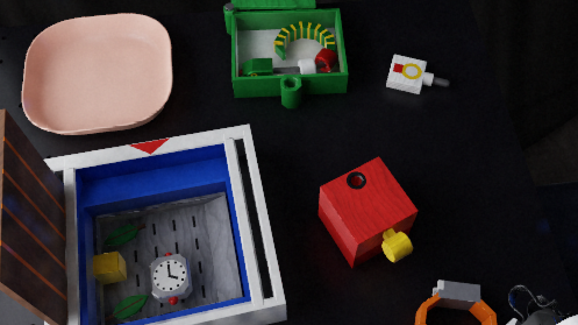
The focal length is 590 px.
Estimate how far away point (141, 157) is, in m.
0.48
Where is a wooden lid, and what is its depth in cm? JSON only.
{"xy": [15, 261], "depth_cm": 34.9}
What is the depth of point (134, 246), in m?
0.47
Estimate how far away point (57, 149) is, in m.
0.53
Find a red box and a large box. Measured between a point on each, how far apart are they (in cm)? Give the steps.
Red box: pixel (359, 232), depth ≈ 45.0 cm
Large box: pixel (88, 177), depth ≈ 48.6 cm
Offset in the image plane ≈ 22.4 cm
Depth offset = 48.6 − 45.0 = 3.6 cm
Straight-line distance = √(offset in the image plane² + depth offset²) = √(22.4² + 3.6²) = 22.7 cm
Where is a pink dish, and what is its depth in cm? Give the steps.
Location: (71, 70)
Opposite edges: (23, 81), (171, 66)
Size in pixels = √((171 − 23)² + (81 − 66)²) = 149 px
Physical size ≈ 13.3 cm
Distance from the camera = focal length × physical size ÷ size in pixels = 590 × 13.3 ÷ 149 = 52.7 cm
